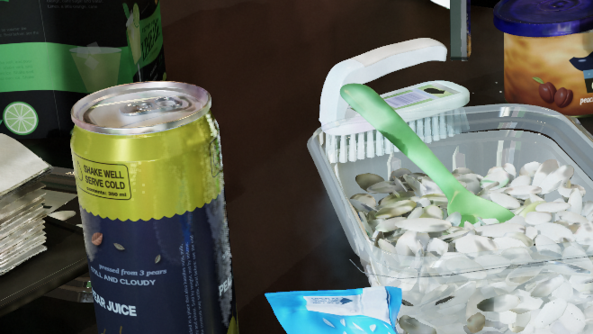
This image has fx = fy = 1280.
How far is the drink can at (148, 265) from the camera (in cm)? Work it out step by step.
Actual size ~ 5.6 cm
Edge pixels: (90, 274), (231, 254)
Size in the image = sqrt((231 - 90)**2 + (274 - 254)**2) = 142 px
Depth = focal length * actual size / size in the image = 1280 * 5.6 / 142 = 50.5 cm
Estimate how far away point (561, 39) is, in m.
0.841
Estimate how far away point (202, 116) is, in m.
0.493
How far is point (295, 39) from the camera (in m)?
1.068
